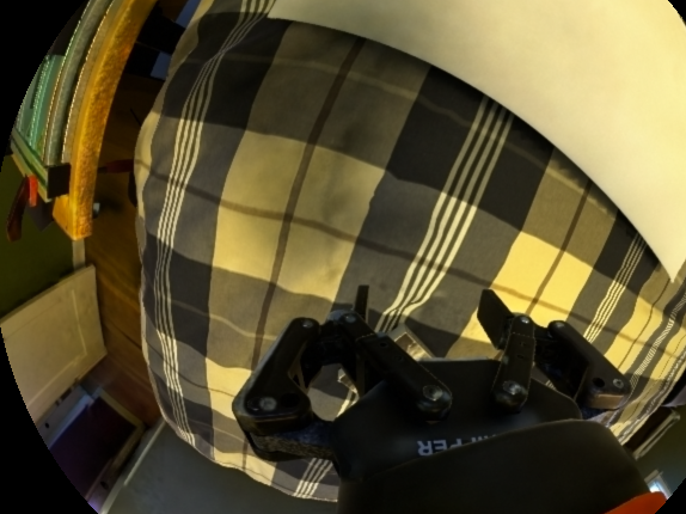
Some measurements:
**Question:** Which way is the surface at (594, 231), left or right of the gripper jaws? Tell me briefly.
**Answer:** The answer is right.

**Question:** Which way is the surface at (201, 47), left or right of the gripper jaws? Tell me briefly.
**Answer:** The answer is left.

**Question:** Which way is the surface at (555, 72), left or right of the gripper jaws? Tell me briefly.
**Answer:** The answer is right.

